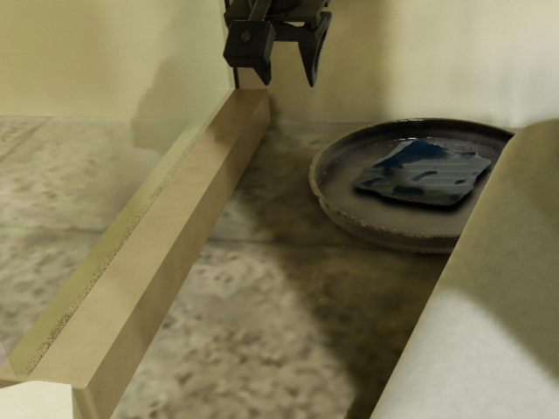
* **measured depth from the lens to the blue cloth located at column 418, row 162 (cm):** 79
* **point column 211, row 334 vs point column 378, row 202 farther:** point column 378, row 202
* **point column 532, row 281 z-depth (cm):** 31
